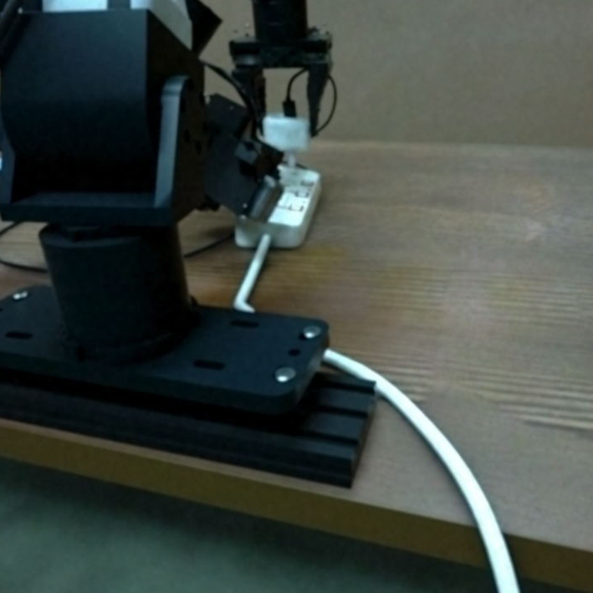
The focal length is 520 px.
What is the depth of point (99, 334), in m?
0.241
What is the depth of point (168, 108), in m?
0.225
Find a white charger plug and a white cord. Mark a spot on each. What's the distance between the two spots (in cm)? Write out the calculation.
White charger plug: at (273, 123), depth ≈ 58.1 cm
White cord: at (496, 549), depth ≈ 20.7 cm
Gap in the image plane ≈ 32.0 cm
Depth gap = 58.1 - 20.7 = 37.4 cm
Total distance = sqrt(gap in the image plane^2 + depth gap^2) = sqrt(32.0^2 + 37.4^2) = 49.2 cm
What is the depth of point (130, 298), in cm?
23.6
